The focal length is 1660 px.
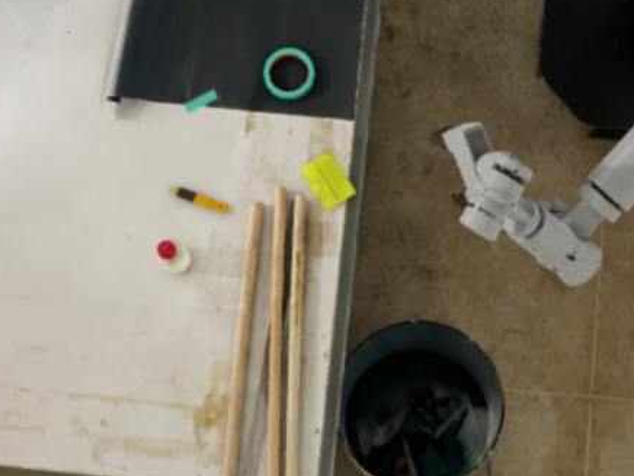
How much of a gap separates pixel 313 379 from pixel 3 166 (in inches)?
28.17

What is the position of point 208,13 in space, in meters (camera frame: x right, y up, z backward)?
(-0.208, 0.430, -3.195)

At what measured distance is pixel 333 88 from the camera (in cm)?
315.6

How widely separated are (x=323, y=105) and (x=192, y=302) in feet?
1.46

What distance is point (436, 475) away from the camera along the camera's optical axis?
386.8 cm

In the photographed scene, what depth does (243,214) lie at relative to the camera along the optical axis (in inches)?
123.04

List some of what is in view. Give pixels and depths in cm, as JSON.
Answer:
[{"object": "teal tape roll", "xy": [310, 72], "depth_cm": 314.4}, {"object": "pale wooden dowel", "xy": [297, 232], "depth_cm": 309.1}]

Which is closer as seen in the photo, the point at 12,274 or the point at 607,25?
the point at 12,274

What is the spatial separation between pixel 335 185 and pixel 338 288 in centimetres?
19.3

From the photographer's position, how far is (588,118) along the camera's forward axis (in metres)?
3.83

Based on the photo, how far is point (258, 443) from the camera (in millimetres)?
3050

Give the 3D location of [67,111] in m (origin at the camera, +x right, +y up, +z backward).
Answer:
(-0.476, 0.241, -3.178)

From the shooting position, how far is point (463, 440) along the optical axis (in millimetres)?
3875

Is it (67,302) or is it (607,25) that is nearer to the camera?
(67,302)

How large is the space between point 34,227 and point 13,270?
88 millimetres

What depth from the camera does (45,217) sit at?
3.15 meters

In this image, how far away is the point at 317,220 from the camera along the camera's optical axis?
311.6 centimetres

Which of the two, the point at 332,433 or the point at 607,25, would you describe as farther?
the point at 607,25
